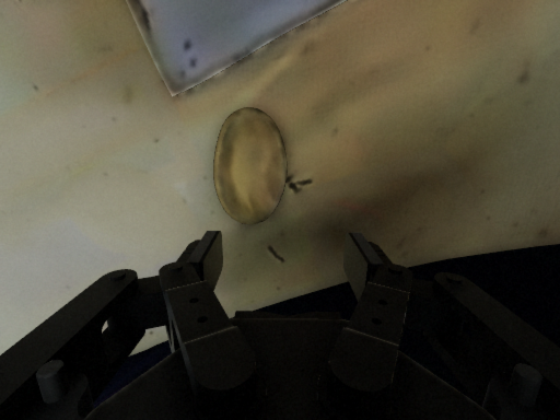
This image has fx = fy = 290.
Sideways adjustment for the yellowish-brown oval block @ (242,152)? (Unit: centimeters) 2.5 centimeters to the left
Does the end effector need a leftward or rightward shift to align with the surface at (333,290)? Right
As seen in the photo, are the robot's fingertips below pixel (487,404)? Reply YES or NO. NO
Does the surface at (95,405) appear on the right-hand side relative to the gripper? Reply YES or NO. NO
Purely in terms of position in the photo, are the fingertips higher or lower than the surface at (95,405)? Higher
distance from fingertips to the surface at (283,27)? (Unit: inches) Approx. 4.9 inches
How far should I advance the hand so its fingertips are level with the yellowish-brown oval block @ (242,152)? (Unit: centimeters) Approx. 4.7 centimeters
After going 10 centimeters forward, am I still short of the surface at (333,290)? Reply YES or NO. NO
